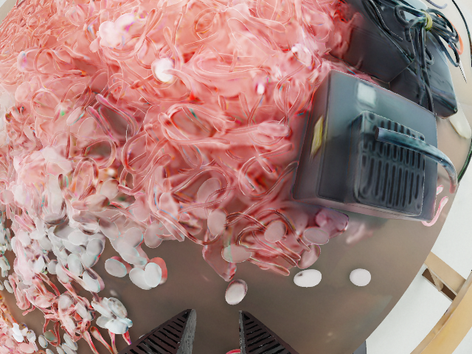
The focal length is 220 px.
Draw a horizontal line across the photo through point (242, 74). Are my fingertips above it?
no
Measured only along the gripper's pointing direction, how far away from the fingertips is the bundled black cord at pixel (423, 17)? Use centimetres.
roughly 5.6 cm
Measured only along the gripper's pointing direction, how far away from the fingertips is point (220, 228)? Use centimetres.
roughly 3.3 cm
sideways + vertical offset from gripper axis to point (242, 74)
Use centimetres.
right by 1.3 cm and up by 11.6 cm
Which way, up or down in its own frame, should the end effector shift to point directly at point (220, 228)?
up
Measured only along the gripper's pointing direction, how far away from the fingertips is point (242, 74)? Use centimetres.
roughly 3.6 cm
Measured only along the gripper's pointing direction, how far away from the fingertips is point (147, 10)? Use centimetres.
roughly 5.0 cm
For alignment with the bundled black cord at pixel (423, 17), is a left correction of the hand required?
no
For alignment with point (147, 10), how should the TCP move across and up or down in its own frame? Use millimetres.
left by 44 mm and up by 164 mm
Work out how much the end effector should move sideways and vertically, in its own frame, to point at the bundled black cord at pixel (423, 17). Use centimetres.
right by 16.0 cm and up by 19.2 cm
